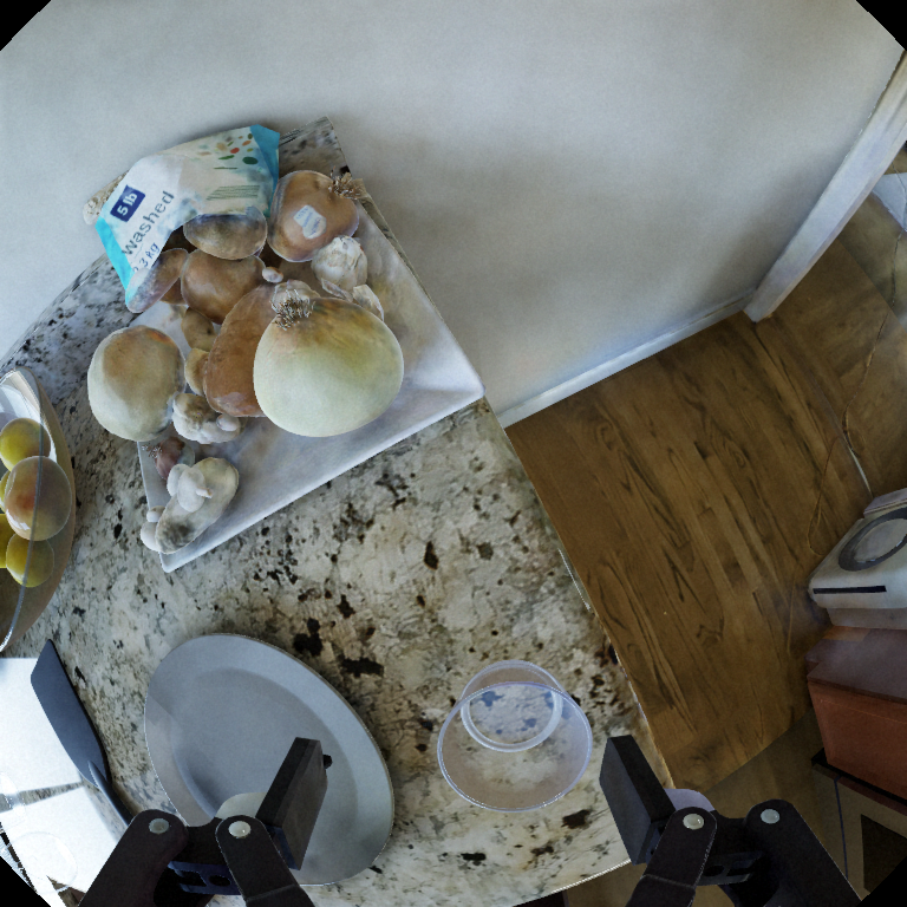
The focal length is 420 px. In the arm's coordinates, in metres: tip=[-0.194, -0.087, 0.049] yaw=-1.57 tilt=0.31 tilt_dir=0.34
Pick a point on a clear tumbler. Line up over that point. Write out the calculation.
Clear tumbler: pixel (495, 738)
Spot straight below the gripper: (475, 696)
Error right in the image ≈ 0.009 m
Error up in the image ≈ -0.053 m
Image right, in the arm's axes = (cos(yaw), sin(yaw)) = (cos(-1.57), sin(-1.57)) = (0.001, -1.000)
Image up, in the arm's axes = (-sin(yaw), cos(yaw)) = (1.000, 0.001)
Move = error right · image right + error up · image up = 0.009 · (0.001, -1.000) + (-0.053) · (1.000, 0.001) = (-0.053, -0.009) m
Goal = tip + move = (-0.194, -0.087) + (-0.053, -0.009) = (-0.247, -0.096) m
Length of the move = √((-0.053)² + (-0.009)²) = 0.054 m
Lined up before moving (within 0.02 m)? 0.054 ≥ 0.02, so no
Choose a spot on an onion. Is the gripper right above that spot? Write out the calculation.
Onion: pixel (324, 352)
Spot straight below the gripper: (475, 696)
Error right in the image ≈ -0.076 m
Error up in the image ≈ 0.169 m
Image right, in the arm's axes = (cos(yaw), sin(yaw)) = (cos(-1.57), sin(-1.57)) = (0.001, -1.000)
Image up, in the arm's axes = (-sin(yaw), cos(yaw)) = (1.000, 0.001)
Move = error right · image right + error up · image up = -0.076 · (0.001, -1.000) + 0.169 · (1.000, 0.001) = (0.169, 0.076) m
Goal = tip + move = (-0.194, -0.087) + (0.169, 0.076) = (-0.025, -0.011) m
Length of the move = √(0.169² + 0.076²) = 0.185 m
Lined up (within 0.02 m)? 0.185 ≥ 0.02, so no
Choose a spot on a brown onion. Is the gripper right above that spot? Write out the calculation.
Brown onion: pixel (321, 202)
Spot straight below the gripper: (475, 696)
Error right in the image ≈ -0.111 m
Error up in the image ≈ 0.322 m
Image right, in the arm's axes = (cos(yaw), sin(yaw)) = (cos(-1.57), sin(-1.57)) = (0.001, -1.000)
Image up, in the arm's axes = (-sin(yaw), cos(yaw)) = (1.000, 0.001)
Move = error right · image right + error up · image up = -0.111 · (0.001, -1.000) + 0.322 · (1.000, 0.001) = (0.322, 0.111) m
Goal = tip + move = (-0.194, -0.087) + (0.322, 0.111) = (0.128, 0.024) m
Length of the move = √(0.322² + 0.111²) = 0.341 m
Lined up (within 0.02 m)? 0.341 ≥ 0.02, so no
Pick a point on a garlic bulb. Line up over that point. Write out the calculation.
Garlic bulb: pixel (206, 429)
Spot straight below the gripper: (475, 696)
Error right in the image ≈ -0.190 m
Error up in the image ≈ 0.150 m
Image right, in the arm's axes = (cos(yaw), sin(yaw)) = (cos(-1.57), sin(-1.57)) = (0.001, -1.000)
Image up, in the arm's axes = (-sin(yaw), cos(yaw)) = (1.000, 0.001)
Move = error right · image right + error up · image up = -0.190 · (0.001, -1.000) + 0.150 · (1.000, 0.001) = (0.150, 0.190) m
Goal = tip + move = (-0.194, -0.087) + (0.150, 0.190) = (-0.044, 0.103) m
Length of the move = √(0.150² + 0.190²) = 0.242 m
Lined up before moving (within 0.02 m)? 0.242 ≥ 0.02, so no
